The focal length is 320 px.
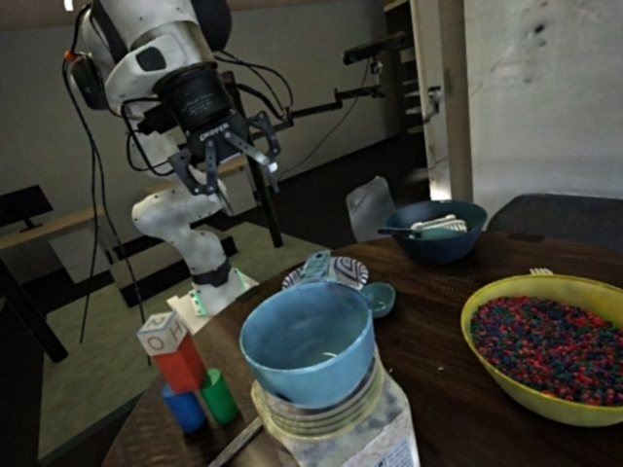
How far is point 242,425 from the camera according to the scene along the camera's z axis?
370 mm

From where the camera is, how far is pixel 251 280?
1.095m

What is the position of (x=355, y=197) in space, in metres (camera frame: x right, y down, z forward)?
(0.277, -0.228, 2.000)

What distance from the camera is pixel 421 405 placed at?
341mm

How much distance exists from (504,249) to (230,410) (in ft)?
1.662

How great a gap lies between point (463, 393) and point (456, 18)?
71.71 inches

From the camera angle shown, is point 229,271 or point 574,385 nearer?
point 574,385

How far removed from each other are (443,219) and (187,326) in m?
0.769

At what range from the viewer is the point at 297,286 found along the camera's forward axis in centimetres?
25.8

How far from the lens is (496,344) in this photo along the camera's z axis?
333mm

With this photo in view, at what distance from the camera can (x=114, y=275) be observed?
4.364 feet

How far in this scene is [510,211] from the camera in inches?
54.29

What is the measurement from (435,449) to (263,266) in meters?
1.040

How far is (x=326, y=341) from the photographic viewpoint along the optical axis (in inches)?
10.31

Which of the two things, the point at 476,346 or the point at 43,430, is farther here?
the point at 43,430

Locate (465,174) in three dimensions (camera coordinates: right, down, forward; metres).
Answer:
(0.902, -0.344, 1.870)

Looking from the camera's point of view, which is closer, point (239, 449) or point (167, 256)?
point (239, 449)

